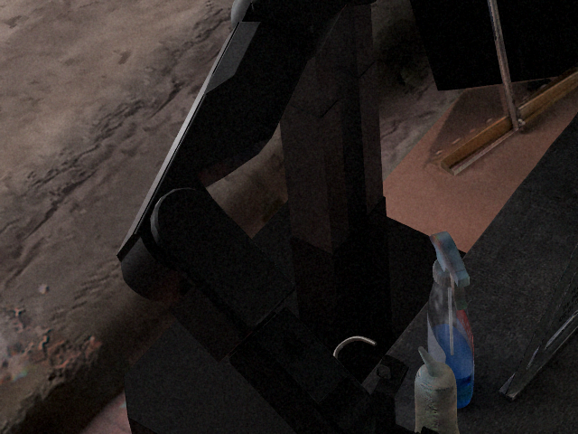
what is distance of the grey set square at 559,331 to the camera
Answer: That's 2.22 metres.
what is distance of pixel 208,407 to the camera
Answer: That's 2.83 metres.
what is distance of pixel 520,301 to the camera
Answer: That's 2.26 metres.
what is distance of pixel 129,235 to the camera
Answer: That's 1.79 metres.
what is distance of pixel 246,27 to the camera
Answer: That's 1.93 metres.
what is distance of pixel 145,390 to the camera
Answer: That's 2.86 metres.
